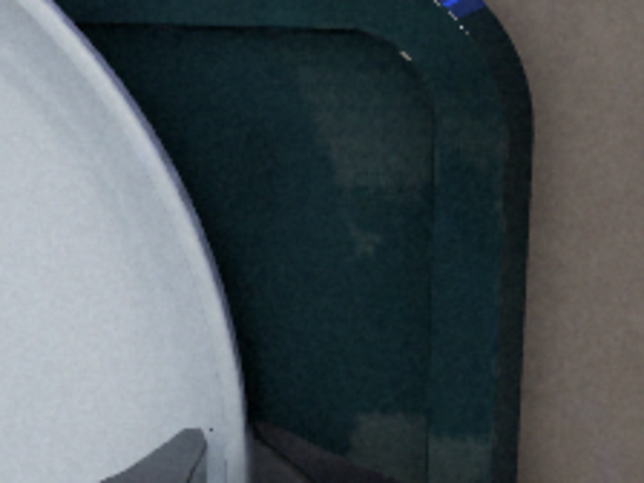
depth from camera for pixel (449, 455)
(Unit: cm) Return JSON. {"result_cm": 21.2}
In this picture, how far from the camera is pixel (242, 150)? (Unit: cm) Return JSON. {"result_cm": 21.4}
Which is nearest the camera out of pixel (386, 96) and pixel (12, 398)? Return JSON. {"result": "pixel (386, 96)"}
I need the actual distance from pixel (449, 455) to pixel (242, 237), not the on-screen one. (Unit: cm) Return JSON. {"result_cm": 5.2}
Which is nearer to the camera, would you say: pixel (159, 470) or pixel (242, 237)? Return JSON. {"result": "pixel (159, 470)"}
Taking depth into account, what's the distance between pixel (386, 96) and pixel (242, 150)? (Unit: cm) Return JSON. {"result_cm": 2.8}
